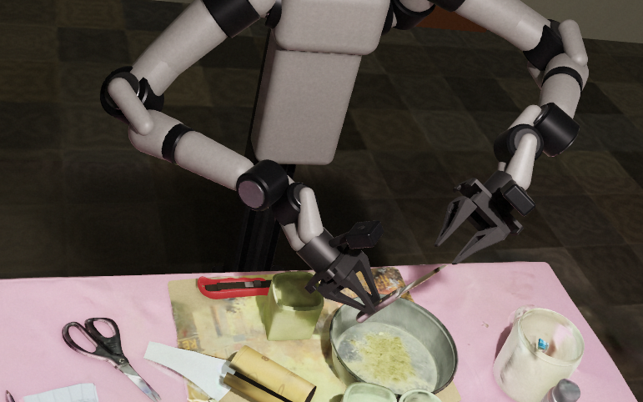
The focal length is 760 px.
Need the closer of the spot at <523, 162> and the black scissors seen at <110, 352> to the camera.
spot at <523, 162>
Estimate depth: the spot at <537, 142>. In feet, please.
3.6
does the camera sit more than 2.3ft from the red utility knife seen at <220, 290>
yep
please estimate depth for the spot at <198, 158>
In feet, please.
3.8
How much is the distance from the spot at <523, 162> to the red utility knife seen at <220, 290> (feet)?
2.0
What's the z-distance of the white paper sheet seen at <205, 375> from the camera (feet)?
4.2
